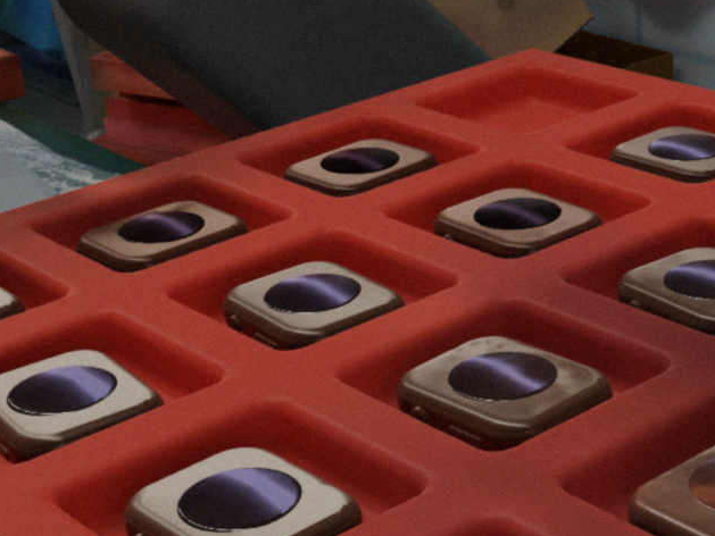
### How far off is the spot at pixel 630,362 from the spot at pixel 23,122? Give it in centimetres.
64.8 centimeters.

### does the spot at pixel 630,362 sit further than 70 centimeters away from the lens
No.

### In this picture, how far from the camera is the spot at pixel 416,343? Give it in centimetres.
41.4 centimeters.

### Which object has the greater depth, the spot at pixel 23,122 or the spot at pixel 232,340?
The spot at pixel 23,122.

### What's the front-to-back distance from the spot at pixel 632,335 to the spot at pixel 16,287, relative to the camera? Give it in centimetres.
8.5 centimeters.

### What's the length of the vector from the spot at pixel 232,340 to the spot at pixel 16,287? Give it in centimetres.
9.4 centimeters.

### Work out how far the spot at pixel 488,260 is from the camera's viewpoint. Give it in centimetres.
45.2 centimeters.

